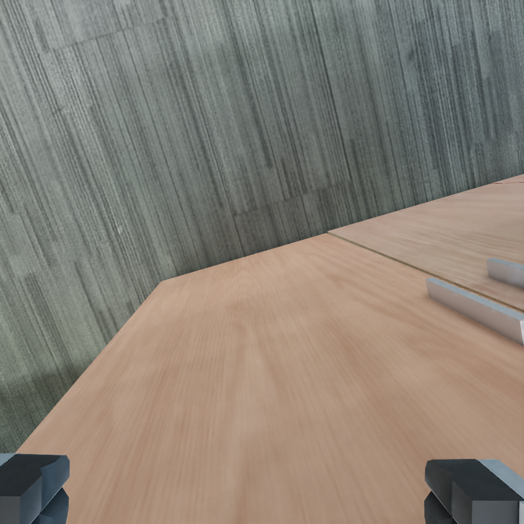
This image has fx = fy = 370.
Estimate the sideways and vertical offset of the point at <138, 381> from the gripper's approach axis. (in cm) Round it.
left: 12 and down: 7
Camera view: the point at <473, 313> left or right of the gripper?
right
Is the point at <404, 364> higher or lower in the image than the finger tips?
higher
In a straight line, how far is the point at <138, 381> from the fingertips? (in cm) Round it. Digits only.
34
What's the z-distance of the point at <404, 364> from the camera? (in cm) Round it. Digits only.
28
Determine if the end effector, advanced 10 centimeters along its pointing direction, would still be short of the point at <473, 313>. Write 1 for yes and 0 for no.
1
